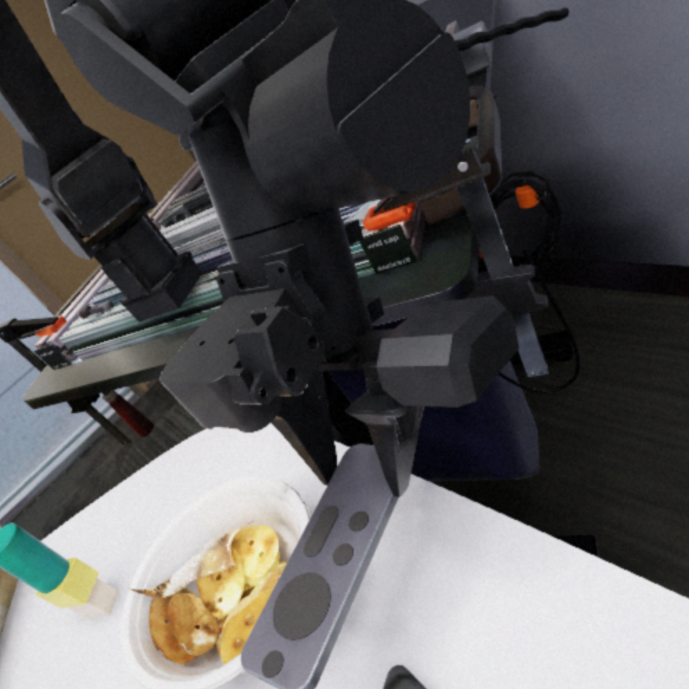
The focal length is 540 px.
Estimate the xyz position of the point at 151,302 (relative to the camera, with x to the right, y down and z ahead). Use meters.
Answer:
(-0.191, -0.041, 0.530)

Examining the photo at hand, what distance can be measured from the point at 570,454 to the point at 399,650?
3.434 ft

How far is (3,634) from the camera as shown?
1.631 ft

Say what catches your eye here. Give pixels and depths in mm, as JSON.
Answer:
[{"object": "dark grey remote", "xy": [298, 657], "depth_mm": 245}, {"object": "yellow block", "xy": [79, 580], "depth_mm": 432}, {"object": "green cylinder block", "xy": [20, 551], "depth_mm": 396}]

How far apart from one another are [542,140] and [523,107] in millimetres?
95

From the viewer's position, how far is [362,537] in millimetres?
280

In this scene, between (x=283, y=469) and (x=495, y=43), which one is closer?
(x=283, y=469)

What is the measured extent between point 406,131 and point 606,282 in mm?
1568

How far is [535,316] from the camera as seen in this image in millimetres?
1641

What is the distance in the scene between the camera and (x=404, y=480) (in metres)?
0.290

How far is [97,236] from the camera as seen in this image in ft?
1.682

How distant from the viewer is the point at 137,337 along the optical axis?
23.92 inches

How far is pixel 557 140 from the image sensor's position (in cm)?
136.7

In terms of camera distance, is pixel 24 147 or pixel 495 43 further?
pixel 495 43

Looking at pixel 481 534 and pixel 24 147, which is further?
pixel 24 147

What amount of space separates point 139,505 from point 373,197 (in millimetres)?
479

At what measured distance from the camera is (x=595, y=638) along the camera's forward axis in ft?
0.906

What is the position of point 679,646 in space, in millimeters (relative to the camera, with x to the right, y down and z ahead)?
(162, 147, 258)
